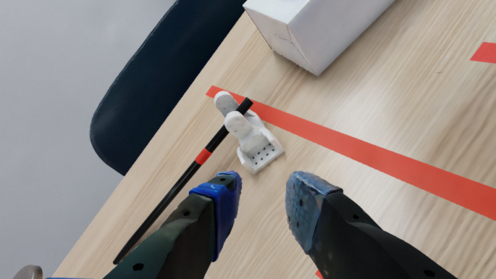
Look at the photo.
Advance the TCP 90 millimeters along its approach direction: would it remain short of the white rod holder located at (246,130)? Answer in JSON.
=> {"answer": true}
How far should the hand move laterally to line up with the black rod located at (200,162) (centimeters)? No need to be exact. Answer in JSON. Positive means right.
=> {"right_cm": -6}
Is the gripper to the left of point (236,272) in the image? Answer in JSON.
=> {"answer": false}
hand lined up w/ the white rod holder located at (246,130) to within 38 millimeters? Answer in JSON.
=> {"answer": false}
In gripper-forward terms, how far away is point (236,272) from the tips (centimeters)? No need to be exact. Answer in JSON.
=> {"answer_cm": 6}
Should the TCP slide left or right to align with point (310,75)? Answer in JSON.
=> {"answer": "right"}
